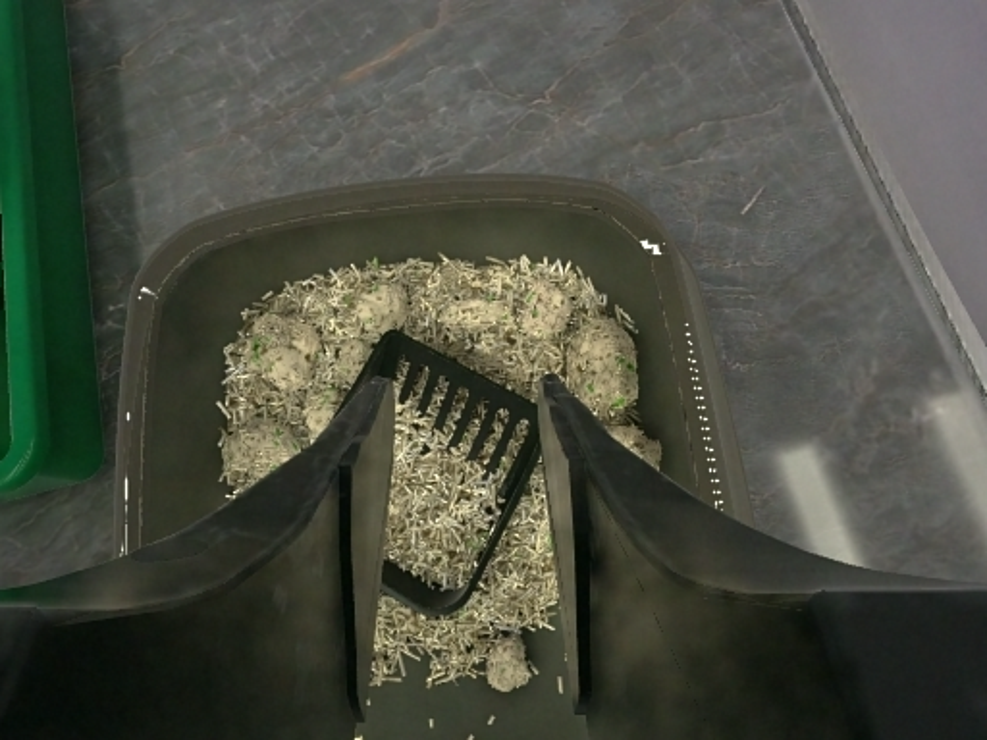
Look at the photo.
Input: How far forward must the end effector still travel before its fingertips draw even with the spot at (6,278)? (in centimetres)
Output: 12.9
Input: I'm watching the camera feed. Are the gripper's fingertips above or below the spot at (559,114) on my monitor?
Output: below
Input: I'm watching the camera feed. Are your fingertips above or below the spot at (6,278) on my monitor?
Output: below
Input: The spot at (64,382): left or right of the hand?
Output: left
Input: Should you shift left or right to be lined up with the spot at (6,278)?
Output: left
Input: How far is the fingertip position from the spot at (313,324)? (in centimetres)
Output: 20.2
